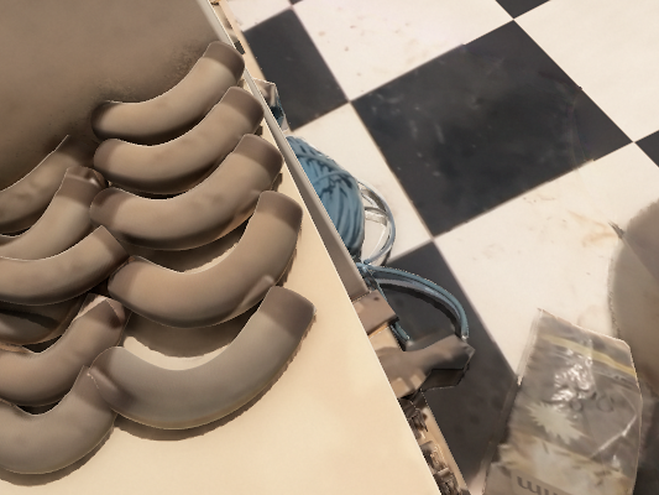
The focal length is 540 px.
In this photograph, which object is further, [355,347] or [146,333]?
[146,333]

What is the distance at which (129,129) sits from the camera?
449 mm

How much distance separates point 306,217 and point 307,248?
27 millimetres

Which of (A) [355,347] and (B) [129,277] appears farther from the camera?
(B) [129,277]

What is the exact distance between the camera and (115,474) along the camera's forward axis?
35.2 cm

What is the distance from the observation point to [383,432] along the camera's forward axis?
0.32 m

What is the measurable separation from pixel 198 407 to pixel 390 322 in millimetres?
625

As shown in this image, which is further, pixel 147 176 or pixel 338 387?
pixel 147 176

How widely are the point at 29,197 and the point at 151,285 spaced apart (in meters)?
0.17

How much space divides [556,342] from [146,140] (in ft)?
2.27

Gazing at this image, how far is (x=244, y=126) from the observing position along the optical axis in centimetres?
42.5

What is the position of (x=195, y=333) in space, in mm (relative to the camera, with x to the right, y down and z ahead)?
(-95, 61, 385)

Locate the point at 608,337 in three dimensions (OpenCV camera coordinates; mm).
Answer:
(443, 142, 860)

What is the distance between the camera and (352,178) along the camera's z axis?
106.5 cm

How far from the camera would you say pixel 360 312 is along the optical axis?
3.105 feet

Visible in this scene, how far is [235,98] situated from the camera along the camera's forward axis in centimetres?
42.5

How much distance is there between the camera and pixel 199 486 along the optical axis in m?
0.33
